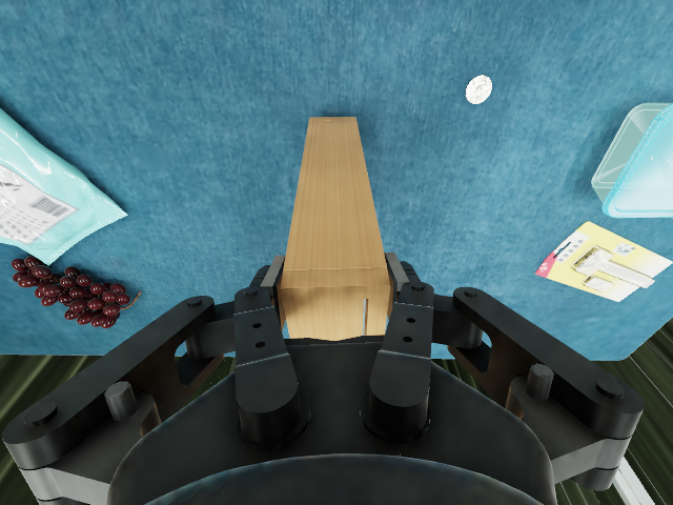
**Question:** Give me the range from the camera to the teal plastic bag seen at x=47, y=222.
(A) 0.73 metres
(B) 0.36 metres
**Answer:** B

**Question:** Could you estimate how far the clear plastic box seen at x=631, y=124 is from the fingertips of the gripper?
(A) 0.38 metres
(B) 0.54 metres
(C) 0.76 metres
**Answer:** A

**Question:** hmm, the teal plastic bag seen at x=47, y=222... left of my hand or right?
(A) left
(B) right
**Answer:** A

